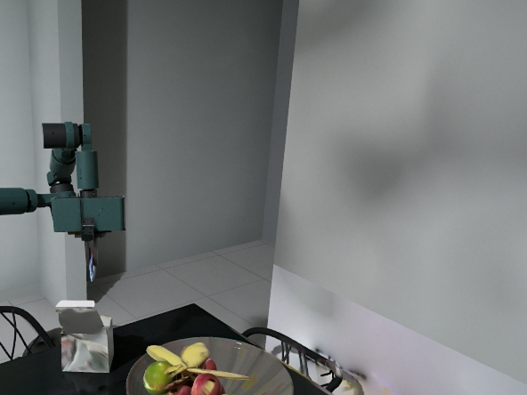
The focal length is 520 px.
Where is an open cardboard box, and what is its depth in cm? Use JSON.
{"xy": [91, 332], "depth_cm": 120.1}
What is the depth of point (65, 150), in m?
1.154
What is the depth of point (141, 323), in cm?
147.8
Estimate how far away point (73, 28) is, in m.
2.529
